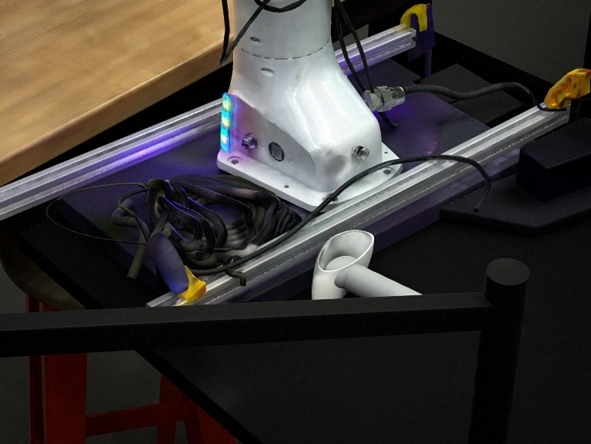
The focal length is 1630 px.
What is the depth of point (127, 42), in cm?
210.3
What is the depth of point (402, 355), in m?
1.652
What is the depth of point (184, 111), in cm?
214.0
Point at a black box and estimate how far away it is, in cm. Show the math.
Location: (549, 161)
Edges: (547, 135), (568, 193)
Apparent size = sqrt((568 - 547)**2 + (193 - 135)**2) = 62 px
Real size ~ 7.0 cm
Distance = focal length * real size / apparent size = 1630 * 7.0 / 62 = 184.0 cm
